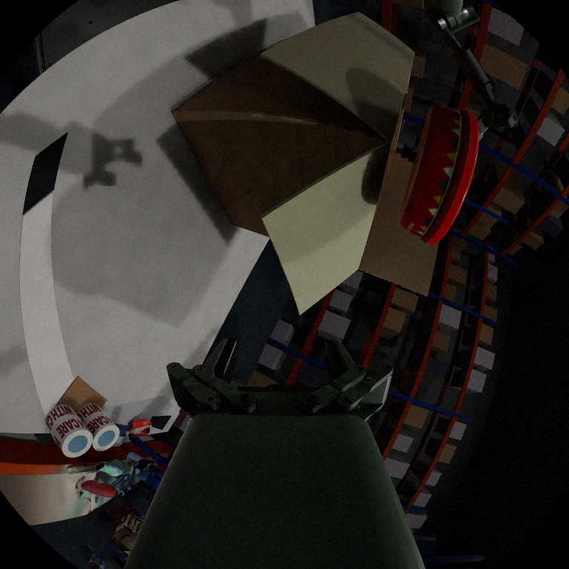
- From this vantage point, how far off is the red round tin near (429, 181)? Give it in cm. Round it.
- 24 centimeters or so.
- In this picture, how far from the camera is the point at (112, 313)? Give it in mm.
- 493 millimeters, roughly.
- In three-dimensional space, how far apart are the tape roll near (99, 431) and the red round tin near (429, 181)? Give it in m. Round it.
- They're about 0.83 meters apart.
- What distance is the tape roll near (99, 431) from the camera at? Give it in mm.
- 401 millimeters, roughly.
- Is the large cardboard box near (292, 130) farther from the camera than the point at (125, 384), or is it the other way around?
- The point at (125, 384) sits farther back.
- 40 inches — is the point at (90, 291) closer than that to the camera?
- Yes.
